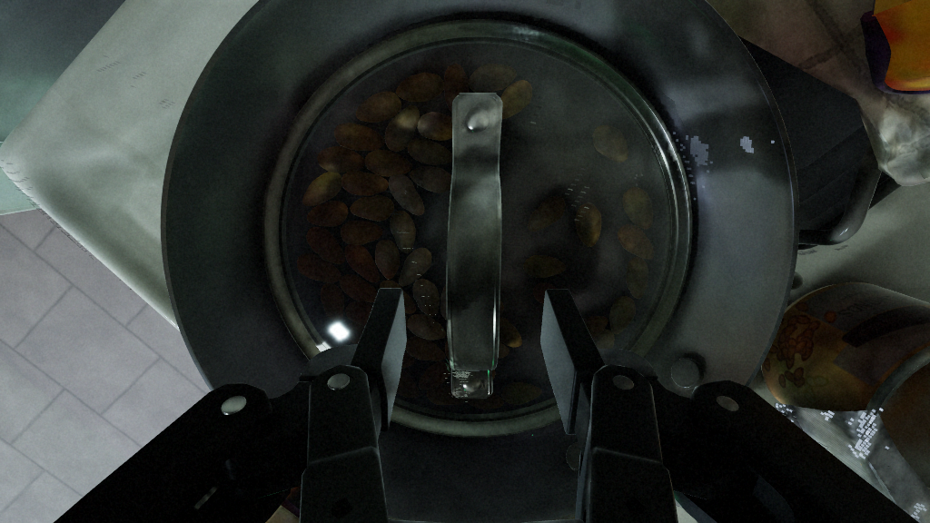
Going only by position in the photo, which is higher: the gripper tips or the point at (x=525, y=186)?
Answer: The point at (x=525, y=186)
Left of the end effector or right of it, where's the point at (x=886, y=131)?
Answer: Right
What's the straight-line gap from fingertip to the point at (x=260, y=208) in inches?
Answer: About 3.7 inches
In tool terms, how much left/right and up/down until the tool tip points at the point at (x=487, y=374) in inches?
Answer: Right 0.2 inches; down 1.7 inches
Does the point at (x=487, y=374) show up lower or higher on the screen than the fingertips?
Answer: Lower
